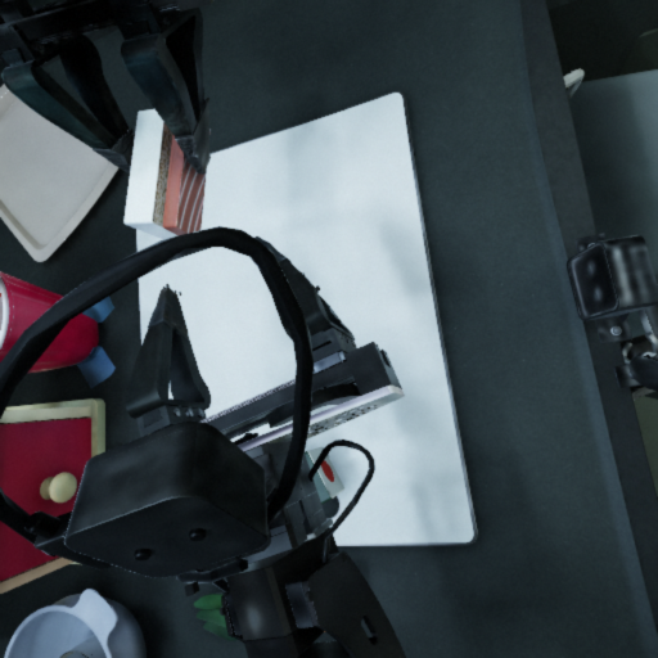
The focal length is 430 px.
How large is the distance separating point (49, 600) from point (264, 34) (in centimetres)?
58.8

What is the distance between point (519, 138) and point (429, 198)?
0.082 meters

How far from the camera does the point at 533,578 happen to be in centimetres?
29.6

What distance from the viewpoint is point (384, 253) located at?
1.160 feet

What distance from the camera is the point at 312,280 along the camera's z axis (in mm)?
369

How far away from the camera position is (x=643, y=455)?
28.9cm

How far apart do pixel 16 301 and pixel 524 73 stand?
44.1 cm

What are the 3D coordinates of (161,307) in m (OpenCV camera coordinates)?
(-0.101, -0.013, 0.259)

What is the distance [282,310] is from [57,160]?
0.512 m

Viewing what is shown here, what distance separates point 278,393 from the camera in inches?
8.34

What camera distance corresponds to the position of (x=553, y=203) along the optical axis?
32.4cm

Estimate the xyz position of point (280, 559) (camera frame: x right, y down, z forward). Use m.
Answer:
(-0.020, 0.097, 0.182)

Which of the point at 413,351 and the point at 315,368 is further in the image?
the point at 413,351

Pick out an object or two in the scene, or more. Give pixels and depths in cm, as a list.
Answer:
- toy sushi rice block (154, 163): 25.5 cm

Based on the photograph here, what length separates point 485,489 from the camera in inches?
12.33

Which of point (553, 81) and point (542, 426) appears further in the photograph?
point (553, 81)

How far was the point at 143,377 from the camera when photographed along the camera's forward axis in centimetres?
23.3

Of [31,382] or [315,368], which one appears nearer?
[315,368]
